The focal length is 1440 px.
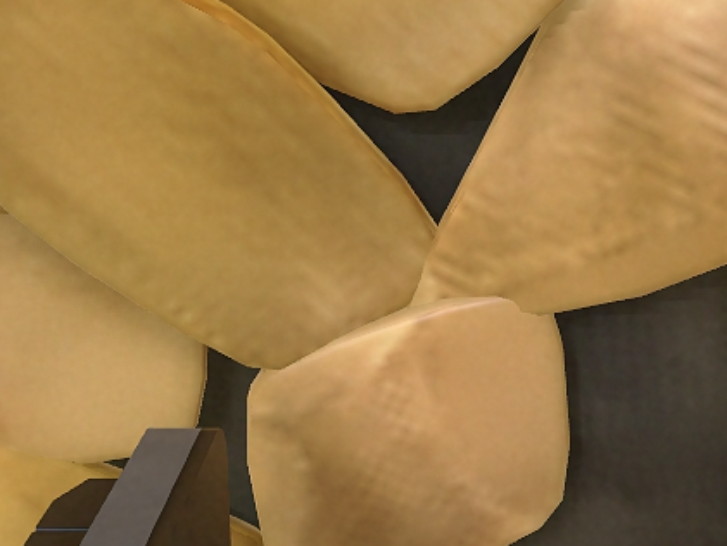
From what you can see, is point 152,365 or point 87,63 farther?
point 152,365

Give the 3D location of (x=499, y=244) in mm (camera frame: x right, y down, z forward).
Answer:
(15, -3, 156)

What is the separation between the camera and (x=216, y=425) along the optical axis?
179 mm

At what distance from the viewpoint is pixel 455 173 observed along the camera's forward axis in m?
0.16

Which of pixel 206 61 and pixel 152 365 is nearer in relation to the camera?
pixel 206 61

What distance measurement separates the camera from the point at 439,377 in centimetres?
16.3

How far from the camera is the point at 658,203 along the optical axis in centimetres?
15.0

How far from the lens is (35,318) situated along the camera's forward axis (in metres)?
0.16

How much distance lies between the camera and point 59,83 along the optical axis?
0.14 meters

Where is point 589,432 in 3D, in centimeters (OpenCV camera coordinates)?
(2.7, 1.9, 17.3)

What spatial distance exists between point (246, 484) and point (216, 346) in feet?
0.09

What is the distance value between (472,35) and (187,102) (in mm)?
30

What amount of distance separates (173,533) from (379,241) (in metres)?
0.05

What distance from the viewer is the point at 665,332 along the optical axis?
166mm

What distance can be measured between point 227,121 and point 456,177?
29 millimetres

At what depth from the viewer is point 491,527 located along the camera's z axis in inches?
6.70
